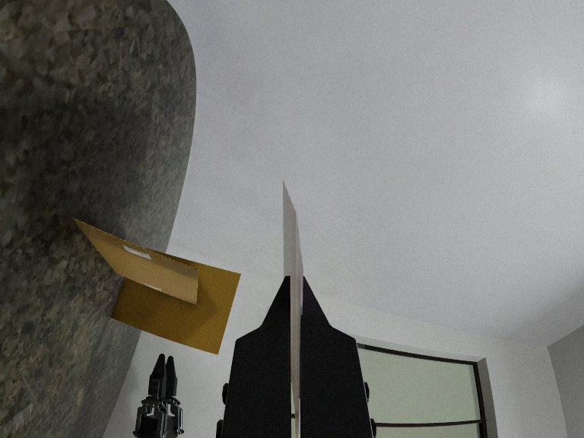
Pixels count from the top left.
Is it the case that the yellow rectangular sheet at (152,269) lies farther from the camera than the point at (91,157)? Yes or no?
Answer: yes
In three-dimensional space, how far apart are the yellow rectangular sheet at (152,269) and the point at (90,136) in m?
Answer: Estimated: 0.150 meters.
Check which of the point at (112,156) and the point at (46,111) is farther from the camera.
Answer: The point at (112,156) is further away.
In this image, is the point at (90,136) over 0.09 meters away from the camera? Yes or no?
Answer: yes
